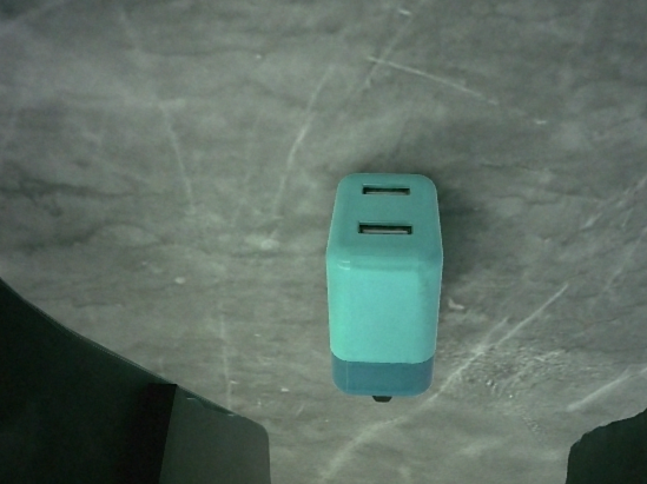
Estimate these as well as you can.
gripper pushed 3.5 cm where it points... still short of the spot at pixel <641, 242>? yes
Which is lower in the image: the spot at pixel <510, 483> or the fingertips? the spot at pixel <510, 483>
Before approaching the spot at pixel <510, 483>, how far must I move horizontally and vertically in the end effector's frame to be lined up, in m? 0.047 m to the right; 0.111 m down
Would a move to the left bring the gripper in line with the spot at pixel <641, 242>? no
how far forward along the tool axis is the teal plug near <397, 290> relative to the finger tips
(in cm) 4.0 cm
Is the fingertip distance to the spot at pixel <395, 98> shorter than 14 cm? yes
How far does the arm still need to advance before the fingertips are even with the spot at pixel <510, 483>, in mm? 116 mm
